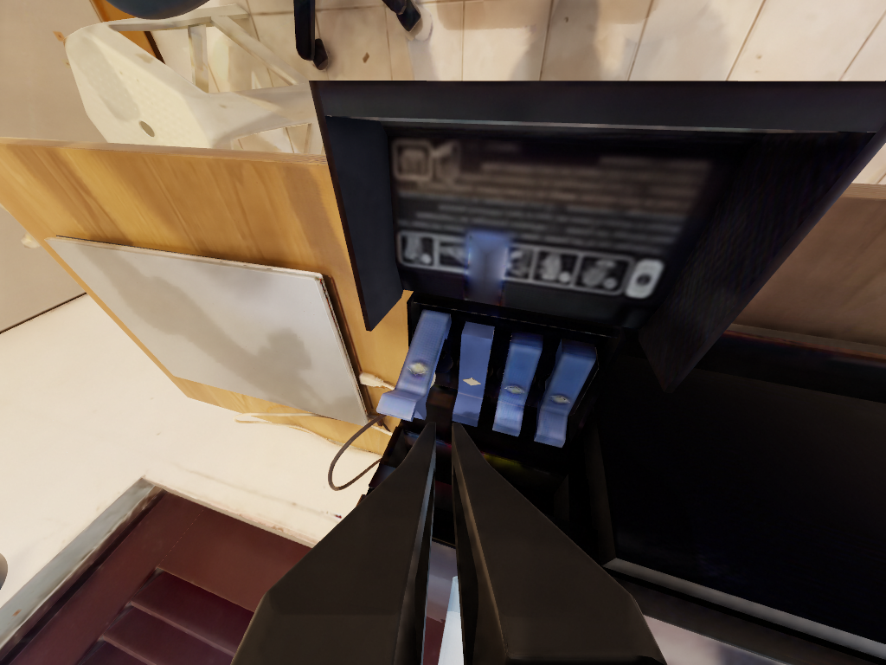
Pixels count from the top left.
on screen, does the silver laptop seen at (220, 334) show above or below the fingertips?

Above

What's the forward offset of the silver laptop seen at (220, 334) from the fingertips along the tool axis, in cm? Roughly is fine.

25 cm

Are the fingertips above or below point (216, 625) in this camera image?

Above

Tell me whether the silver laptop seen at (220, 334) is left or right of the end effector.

Left

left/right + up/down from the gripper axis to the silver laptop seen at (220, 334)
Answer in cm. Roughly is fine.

Left by 28 cm and down by 6 cm

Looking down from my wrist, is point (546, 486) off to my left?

No

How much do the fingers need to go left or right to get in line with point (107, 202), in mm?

Left by 344 mm

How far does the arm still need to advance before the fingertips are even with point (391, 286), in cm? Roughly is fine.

1 cm

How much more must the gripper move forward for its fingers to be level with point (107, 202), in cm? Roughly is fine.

24 cm

